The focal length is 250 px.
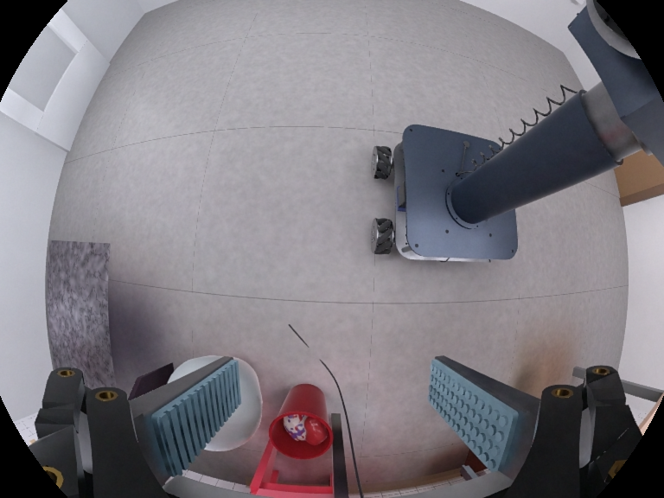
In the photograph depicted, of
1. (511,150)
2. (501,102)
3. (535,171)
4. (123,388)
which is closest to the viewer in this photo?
(535,171)

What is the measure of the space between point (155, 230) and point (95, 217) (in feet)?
1.820

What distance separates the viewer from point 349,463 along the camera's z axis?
3.008 ft

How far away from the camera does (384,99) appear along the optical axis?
1121 mm

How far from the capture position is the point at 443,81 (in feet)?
3.791

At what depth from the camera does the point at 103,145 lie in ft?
3.498

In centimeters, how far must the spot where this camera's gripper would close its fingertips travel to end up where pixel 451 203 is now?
80.0

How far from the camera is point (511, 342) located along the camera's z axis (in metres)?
1.001

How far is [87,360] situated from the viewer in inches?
35.91

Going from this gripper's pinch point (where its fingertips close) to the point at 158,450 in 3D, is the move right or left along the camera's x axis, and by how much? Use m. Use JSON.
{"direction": "left", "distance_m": 0.046}

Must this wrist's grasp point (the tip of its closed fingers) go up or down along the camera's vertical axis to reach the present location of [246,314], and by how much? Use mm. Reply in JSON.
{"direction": "down", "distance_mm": 213}

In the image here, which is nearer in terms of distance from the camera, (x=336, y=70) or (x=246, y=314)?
(x=246, y=314)

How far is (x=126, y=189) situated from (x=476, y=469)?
101.99 inches

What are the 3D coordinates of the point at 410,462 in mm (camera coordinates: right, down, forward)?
(407, 1113, 920)

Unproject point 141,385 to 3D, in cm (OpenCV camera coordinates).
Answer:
(-75.6, 54.0, 68.4)

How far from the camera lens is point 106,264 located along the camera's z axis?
986 mm

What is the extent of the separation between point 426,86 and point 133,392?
80.02 inches

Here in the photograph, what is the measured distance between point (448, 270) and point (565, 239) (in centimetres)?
95.1

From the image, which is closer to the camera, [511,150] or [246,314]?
[511,150]

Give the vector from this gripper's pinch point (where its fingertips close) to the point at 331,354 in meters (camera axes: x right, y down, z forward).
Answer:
(-0.003, 0.380, 0.870)

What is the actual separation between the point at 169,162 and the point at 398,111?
121.0 centimetres

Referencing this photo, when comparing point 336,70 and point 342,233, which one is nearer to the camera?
point 342,233

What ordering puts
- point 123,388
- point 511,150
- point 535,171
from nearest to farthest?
point 535,171
point 511,150
point 123,388

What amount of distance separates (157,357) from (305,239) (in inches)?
37.63

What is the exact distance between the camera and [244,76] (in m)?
1.124

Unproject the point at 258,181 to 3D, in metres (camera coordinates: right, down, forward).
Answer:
(-0.325, -0.298, 1.054)

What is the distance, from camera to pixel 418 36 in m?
1.203
